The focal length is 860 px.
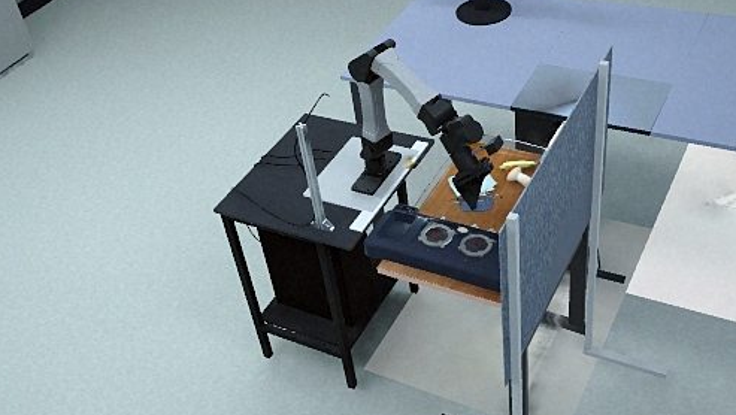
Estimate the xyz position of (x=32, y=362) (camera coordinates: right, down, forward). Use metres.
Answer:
(-1.214, 0.559, 3.075)

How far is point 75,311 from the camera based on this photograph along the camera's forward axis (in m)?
3.250

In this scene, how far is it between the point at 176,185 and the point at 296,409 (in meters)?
1.406

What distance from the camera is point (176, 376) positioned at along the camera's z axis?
2.937 meters

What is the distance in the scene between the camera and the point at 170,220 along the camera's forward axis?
360.5 cm

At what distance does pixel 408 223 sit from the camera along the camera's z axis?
2340 mm

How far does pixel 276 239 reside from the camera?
8.744 feet

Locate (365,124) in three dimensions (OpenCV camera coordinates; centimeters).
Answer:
(-0.8, -23.1, 239.4)

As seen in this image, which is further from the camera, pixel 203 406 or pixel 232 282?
pixel 232 282

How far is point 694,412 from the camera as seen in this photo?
2.585 meters

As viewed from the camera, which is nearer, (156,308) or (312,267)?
(312,267)

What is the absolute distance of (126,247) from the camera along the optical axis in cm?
350.6

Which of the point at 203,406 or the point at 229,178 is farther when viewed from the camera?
the point at 229,178

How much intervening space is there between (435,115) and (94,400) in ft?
5.263

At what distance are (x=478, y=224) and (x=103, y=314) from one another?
1615mm

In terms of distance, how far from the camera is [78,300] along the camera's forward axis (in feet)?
10.804

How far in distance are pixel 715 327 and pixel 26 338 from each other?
2.430 m
